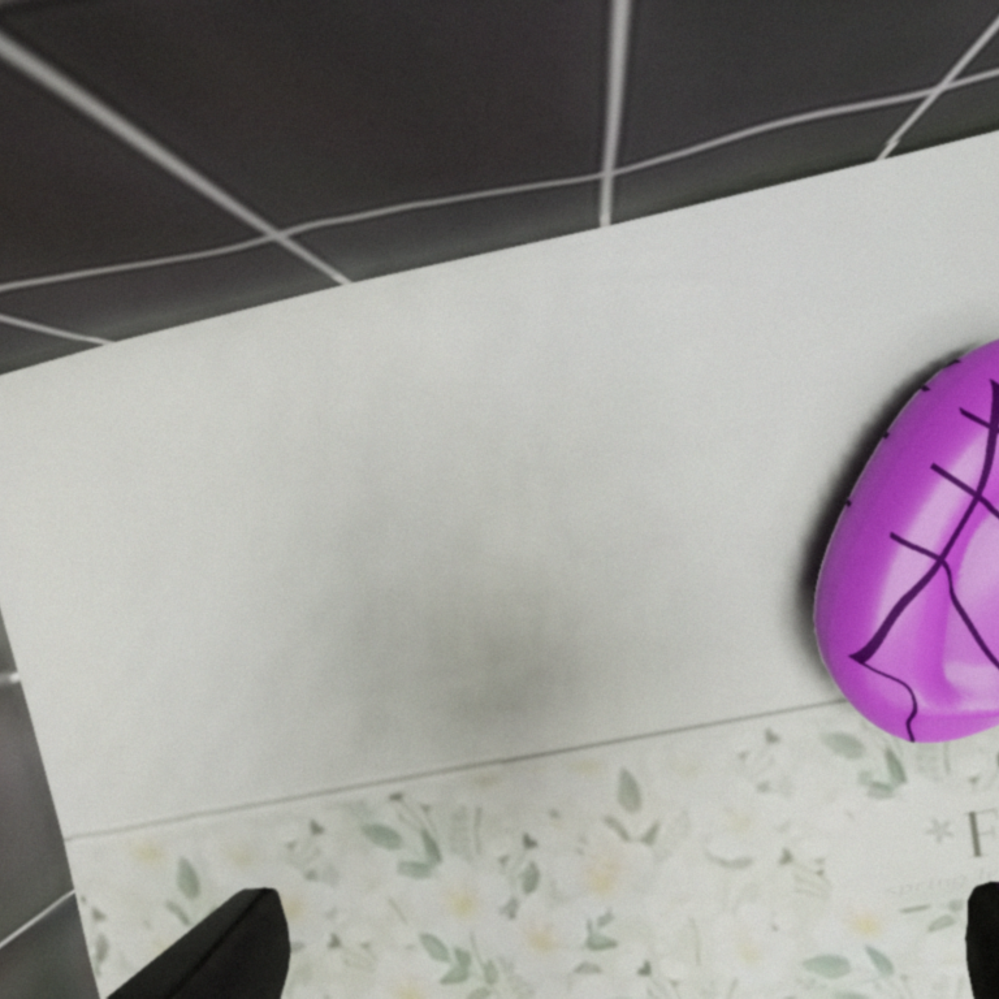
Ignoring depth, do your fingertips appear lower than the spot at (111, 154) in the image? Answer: yes
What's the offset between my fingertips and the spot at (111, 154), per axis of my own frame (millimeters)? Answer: left by 127 mm; up by 109 mm; forward by 117 mm
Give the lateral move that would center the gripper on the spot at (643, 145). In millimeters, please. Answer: right by 11 mm
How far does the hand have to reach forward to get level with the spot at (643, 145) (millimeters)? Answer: 188 mm
